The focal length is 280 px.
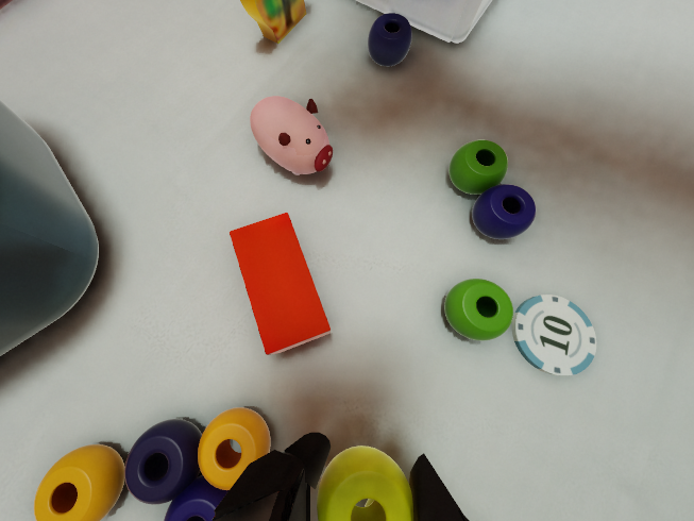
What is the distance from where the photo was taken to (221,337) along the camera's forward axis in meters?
0.144

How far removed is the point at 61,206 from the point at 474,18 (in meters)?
0.271

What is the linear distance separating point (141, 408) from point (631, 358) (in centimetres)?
25.0

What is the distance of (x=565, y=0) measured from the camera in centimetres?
23.5

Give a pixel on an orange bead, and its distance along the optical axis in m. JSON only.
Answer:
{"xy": [81, 484], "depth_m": 0.106}

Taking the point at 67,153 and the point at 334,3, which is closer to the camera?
the point at 67,153

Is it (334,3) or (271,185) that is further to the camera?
(334,3)

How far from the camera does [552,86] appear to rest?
208 mm

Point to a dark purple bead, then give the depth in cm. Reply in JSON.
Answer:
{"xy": [165, 464], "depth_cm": 12.2}

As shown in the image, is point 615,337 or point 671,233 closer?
point 615,337

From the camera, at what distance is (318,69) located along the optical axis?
20.1cm

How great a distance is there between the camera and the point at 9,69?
184mm

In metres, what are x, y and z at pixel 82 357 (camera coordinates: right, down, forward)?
(-0.137, 0.050, 0.136)

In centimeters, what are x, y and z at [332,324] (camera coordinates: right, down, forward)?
(-0.9, 3.5, 15.0)

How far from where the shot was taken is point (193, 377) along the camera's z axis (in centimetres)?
13.7

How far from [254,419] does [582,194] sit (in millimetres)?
223

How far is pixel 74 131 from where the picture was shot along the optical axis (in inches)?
6.83

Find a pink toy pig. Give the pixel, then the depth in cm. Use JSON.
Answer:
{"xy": [278, 132], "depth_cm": 14.9}

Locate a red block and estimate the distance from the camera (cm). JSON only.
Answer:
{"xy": [292, 306], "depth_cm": 12.2}

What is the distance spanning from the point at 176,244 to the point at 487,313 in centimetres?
17.3

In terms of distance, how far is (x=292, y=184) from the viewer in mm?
173

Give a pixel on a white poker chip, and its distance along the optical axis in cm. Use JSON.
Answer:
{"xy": [559, 350], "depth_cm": 15.2}
